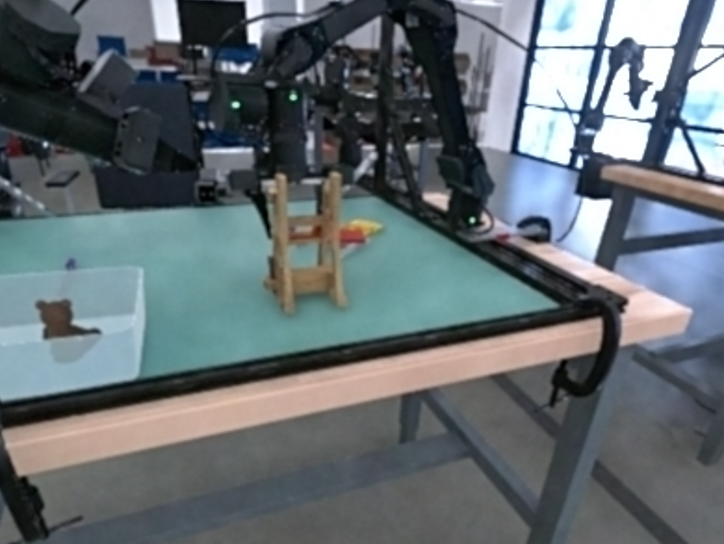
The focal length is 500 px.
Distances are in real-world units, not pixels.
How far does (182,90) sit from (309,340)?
2.149 m

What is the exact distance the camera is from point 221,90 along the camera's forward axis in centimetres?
67.6

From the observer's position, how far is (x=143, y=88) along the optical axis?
238.3cm

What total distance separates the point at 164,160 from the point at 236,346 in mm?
230

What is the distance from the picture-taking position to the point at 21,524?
1.362 feet

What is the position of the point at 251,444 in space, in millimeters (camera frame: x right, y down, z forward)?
(-379, 606, 1630)

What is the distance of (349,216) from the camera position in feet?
3.815

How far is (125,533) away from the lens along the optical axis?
94.6 cm

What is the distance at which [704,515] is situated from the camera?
140.4 centimetres

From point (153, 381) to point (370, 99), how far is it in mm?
1179

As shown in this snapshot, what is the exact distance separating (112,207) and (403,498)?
1.934 meters

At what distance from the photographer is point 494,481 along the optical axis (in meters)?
1.125

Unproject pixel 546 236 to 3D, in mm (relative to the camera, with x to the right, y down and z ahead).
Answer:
(371, -59, 1017)

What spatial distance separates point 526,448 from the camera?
165.9 centimetres

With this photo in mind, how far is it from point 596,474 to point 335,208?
1.407 m

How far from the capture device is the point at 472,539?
4.248 feet

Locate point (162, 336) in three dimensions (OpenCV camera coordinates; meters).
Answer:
(-0.251, 0.088, 0.618)
